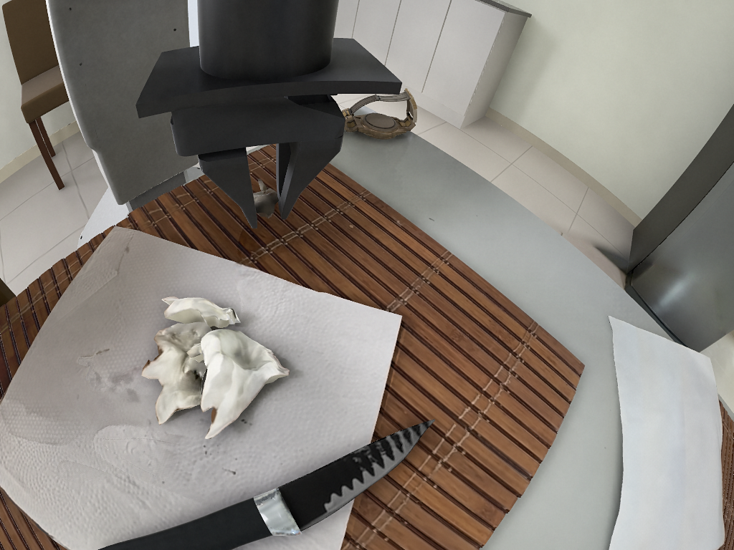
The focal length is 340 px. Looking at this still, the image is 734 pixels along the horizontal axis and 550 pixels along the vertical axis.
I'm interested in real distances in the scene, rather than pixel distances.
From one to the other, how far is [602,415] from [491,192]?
0.216 m

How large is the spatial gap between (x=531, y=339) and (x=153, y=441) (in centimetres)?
23.2

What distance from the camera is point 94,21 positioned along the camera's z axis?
0.723 ft

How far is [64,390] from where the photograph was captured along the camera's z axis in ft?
0.414

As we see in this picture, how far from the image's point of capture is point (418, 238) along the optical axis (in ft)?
0.784

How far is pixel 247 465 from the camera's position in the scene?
0.134m

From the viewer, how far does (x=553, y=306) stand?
0.231 m

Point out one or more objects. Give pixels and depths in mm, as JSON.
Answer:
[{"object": "crumpled off-white chunk", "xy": [229, 382], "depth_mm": 138}, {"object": "white paper towel", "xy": [678, 377], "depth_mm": 209}, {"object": "black serrated knife", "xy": [314, 503], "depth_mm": 128}]

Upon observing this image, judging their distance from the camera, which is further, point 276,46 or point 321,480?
point 321,480

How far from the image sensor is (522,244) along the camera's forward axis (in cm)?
26.4

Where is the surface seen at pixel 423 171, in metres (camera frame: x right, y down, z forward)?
(0.051, -0.094, 0.293)

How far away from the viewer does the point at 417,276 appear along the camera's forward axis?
0.722 feet

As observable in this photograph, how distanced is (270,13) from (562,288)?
0.268 meters

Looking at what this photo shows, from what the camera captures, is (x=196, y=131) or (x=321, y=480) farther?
(x=321, y=480)

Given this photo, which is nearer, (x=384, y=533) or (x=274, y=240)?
(x=384, y=533)

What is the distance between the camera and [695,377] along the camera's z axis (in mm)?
212

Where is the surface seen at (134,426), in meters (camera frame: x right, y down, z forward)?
(-0.116, 0.075, 0.128)

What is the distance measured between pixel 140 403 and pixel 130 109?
0.425m
